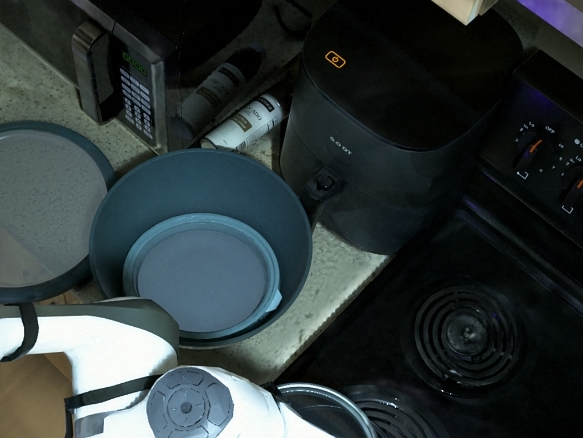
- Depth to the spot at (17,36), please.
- It's roughly 5.4 feet from the lens.
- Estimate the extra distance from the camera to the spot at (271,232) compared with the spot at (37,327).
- 2.1 feet farther.
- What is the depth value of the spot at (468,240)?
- 5.0 feet from the camera.
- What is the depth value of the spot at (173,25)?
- Somewhere near 4.6 feet.
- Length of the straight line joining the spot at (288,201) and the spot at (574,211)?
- Close to 1.3 feet.
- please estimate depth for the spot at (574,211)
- I'd say 4.5 feet.
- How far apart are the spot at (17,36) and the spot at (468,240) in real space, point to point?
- My estimate is 2.5 feet.
